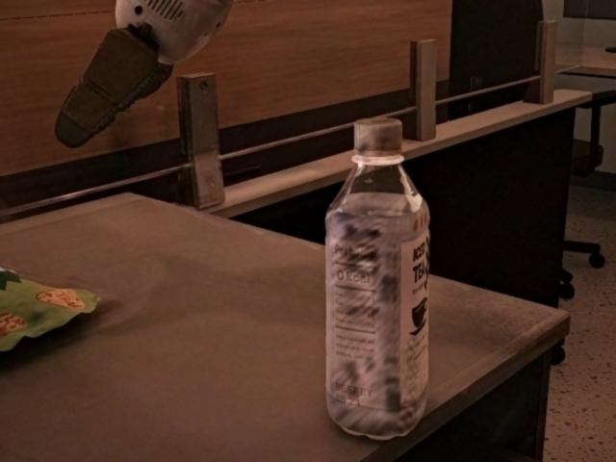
Question: How far is the spot at <30, 343> from the clear plastic bottle at <377, 275>? Report lengths in centimetres. Roughly is fine.
Answer: 33

Question: Farther one, the spot at <339, 135> or the clear plastic bottle at <377, 275>?
Answer: spot at <339, 135>

Question: Please report the distance between the lens and the spot at <262, 347>. Report lengths in centimetres. Roughly is fine.
Answer: 71

Question: Is the spot at <446, 220> further away from the camera than the spot at <30, 343>? Return a boolean.
Answer: True

Question: Need depth of the spot at <545, 353> from the camera. Report lengths in centimetres. Roughly is fine.
Answer: 78

